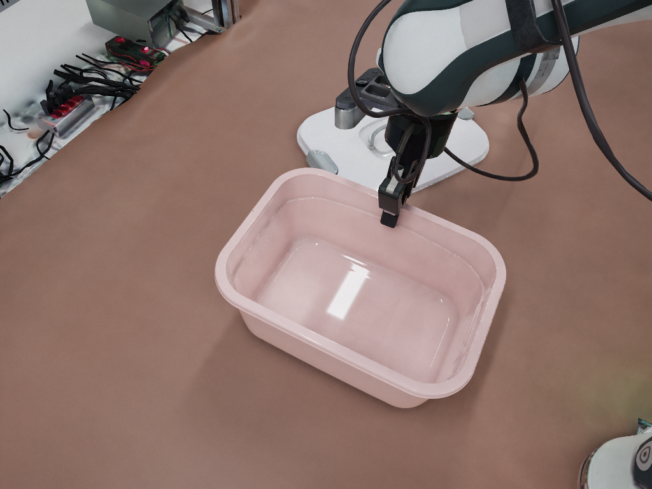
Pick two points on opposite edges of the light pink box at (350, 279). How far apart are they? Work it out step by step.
Real size ≈ 33.0 cm
Edges: (239, 226), (484, 343)
Size in the image = sqrt((484 - 239)^2 + (343 - 226)^2) = 272 px
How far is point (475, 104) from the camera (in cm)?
45.0
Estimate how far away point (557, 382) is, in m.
0.734
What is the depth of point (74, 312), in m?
0.744
